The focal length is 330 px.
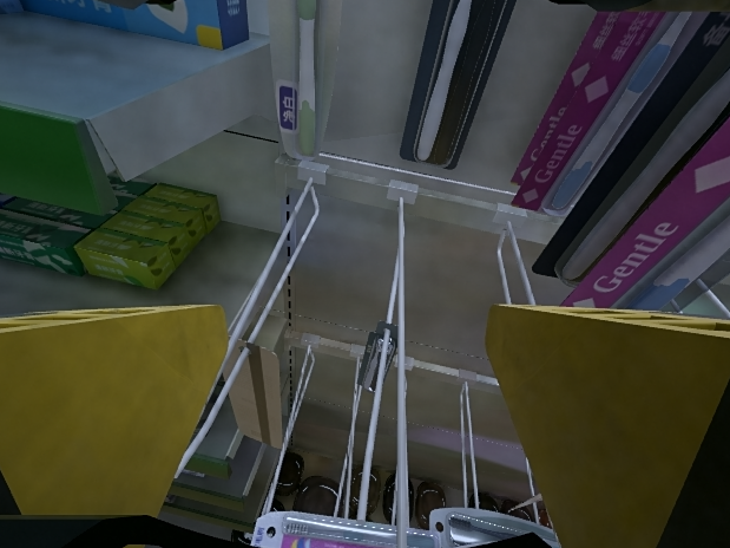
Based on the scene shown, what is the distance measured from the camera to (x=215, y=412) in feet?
0.700

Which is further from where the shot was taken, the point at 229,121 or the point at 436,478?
the point at 436,478

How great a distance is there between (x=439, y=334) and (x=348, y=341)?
0.166 meters

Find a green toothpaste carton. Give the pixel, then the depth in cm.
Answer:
[24, 240], 33.3 cm

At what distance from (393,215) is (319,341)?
288 mm

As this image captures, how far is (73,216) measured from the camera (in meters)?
0.368

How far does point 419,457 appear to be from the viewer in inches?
36.20

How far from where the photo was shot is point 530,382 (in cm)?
7.4

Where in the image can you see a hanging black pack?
(473, 41)

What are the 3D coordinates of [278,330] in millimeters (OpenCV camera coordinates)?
(-149, 97, 574)

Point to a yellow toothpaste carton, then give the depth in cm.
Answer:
(100, 245), 34.3 cm

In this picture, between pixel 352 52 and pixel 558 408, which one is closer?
pixel 558 408

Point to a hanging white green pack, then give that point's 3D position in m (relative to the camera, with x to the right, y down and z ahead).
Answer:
(308, 86), at (-0.040, -0.132, 0.233)

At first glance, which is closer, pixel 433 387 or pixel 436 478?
pixel 433 387

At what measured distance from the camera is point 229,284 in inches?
15.11

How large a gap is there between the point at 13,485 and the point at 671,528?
0.266 feet

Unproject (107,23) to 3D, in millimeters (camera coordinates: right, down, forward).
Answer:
(-187, -182, 240)

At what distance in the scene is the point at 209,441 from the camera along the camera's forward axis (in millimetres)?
436

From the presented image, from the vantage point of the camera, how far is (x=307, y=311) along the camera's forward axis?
0.570m

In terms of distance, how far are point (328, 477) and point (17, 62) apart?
1.107 m

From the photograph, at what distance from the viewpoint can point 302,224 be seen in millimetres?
447
